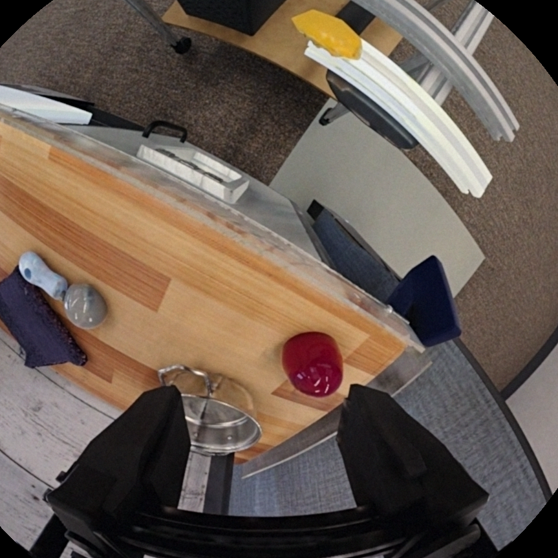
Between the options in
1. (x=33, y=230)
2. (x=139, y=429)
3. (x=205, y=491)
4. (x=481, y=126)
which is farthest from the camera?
(x=481, y=126)

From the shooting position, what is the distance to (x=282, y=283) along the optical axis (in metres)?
0.14

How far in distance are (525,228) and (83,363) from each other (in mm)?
1380

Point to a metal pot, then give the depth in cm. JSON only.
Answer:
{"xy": [210, 401], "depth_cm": 19.0}

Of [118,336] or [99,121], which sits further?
[99,121]

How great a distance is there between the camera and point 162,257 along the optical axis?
128 mm

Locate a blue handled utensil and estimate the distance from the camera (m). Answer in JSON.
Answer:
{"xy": [86, 302], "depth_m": 0.125}

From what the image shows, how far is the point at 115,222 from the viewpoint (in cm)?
11.7

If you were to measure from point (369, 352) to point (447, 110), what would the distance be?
787mm

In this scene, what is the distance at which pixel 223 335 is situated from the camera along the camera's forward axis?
6.13 inches

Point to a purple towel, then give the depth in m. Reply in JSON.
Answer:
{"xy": [26, 321], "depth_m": 0.134}

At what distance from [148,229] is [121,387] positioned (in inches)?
6.54

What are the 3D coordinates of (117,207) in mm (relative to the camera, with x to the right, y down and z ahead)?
(-90, -41, 113)

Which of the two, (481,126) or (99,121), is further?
(481,126)

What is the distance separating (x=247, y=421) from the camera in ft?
0.65

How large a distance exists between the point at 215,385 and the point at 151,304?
0.07 metres

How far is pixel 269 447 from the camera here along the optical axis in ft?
0.78

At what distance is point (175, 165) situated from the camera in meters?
0.19

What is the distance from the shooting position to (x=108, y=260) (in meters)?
0.13

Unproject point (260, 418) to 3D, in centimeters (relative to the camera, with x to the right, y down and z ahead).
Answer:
(-1.6, 13.1, 20.5)
